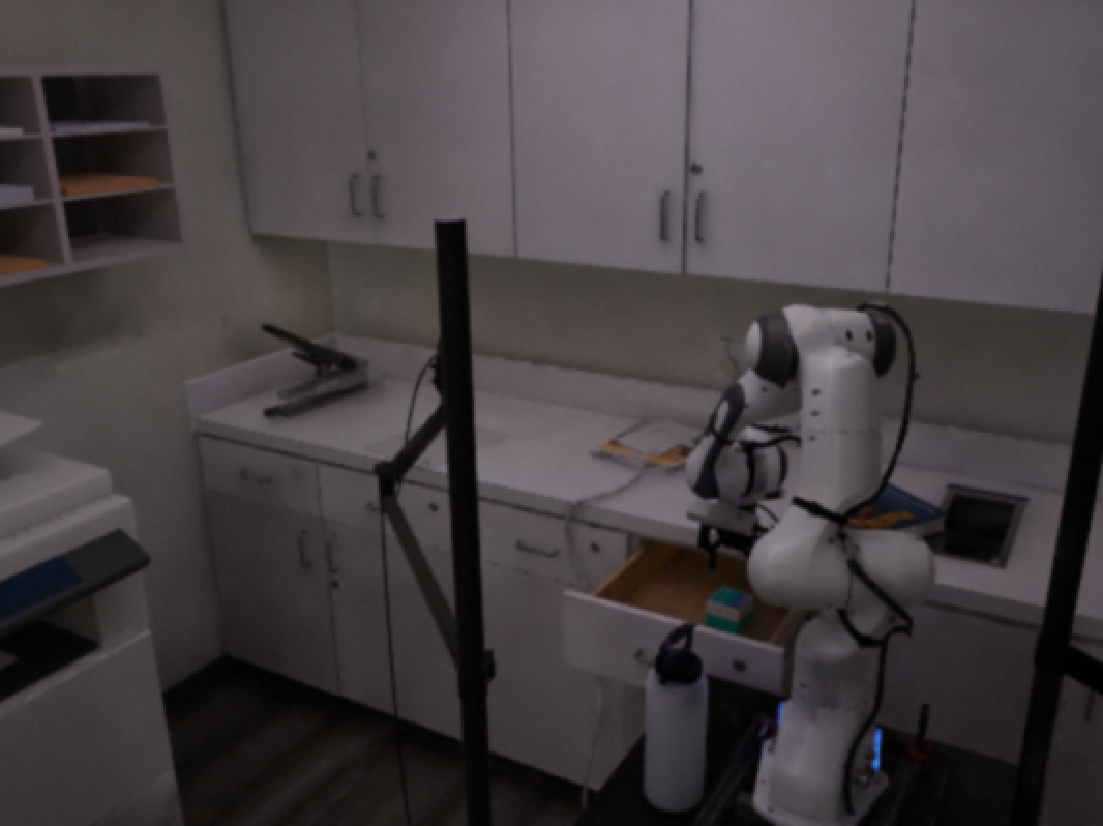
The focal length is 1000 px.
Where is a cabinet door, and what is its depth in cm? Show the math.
Pixel: (783, 197)
Endpoints: (689, 139), (899, 145)
Apparent size = sqrt((899 - 689)^2 + (145 - 139)^2) = 210 px
Actual size: about 43.7 cm
Depth = focal length * actual size / apparent size = 1000 * 43.7 / 210 = 208.1 cm
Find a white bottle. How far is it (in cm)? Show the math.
Pixel: (665, 738)
Endpoints: (645, 739), (705, 741)
Apparent size = sqrt((705 - 645)^2 + (741 - 739)^2) = 60 px
Actual size: about 8.6 cm
Depth = focal length * actual size / apparent size = 1000 * 8.6 / 60 = 143.3 cm
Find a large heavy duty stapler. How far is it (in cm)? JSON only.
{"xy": [315, 398], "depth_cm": 287.9}
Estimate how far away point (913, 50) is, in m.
1.88
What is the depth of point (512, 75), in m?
2.31
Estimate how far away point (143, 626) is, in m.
1.95
